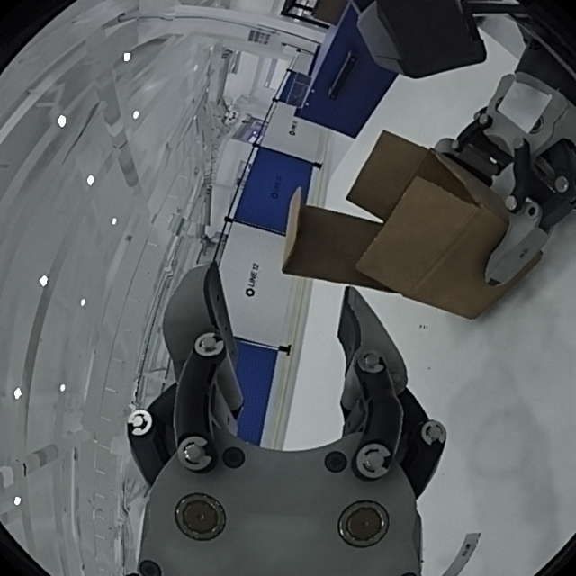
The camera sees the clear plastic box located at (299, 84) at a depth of 57.0 centimeters.
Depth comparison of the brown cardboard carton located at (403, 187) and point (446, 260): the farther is the brown cardboard carton located at (403, 187).
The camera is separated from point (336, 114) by 62.6 centimeters.
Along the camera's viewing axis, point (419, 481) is 5.5 centimeters out.
